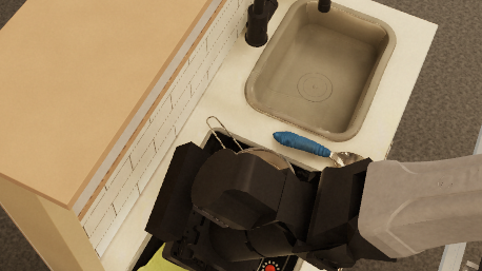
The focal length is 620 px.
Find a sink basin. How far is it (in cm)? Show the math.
Location: (330, 90)
Opposite edges: (267, 44), (376, 89)
Apparent size = sqrt((376 - 267)^2 + (89 - 44)^2) = 118 px
Real size: about 17.7 cm
Distance from the camera = focal length * real size / apparent size = 620 * 17.7 / 118 = 93.0 cm
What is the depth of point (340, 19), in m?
1.000
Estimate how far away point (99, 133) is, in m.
0.374
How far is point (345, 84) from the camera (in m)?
0.992
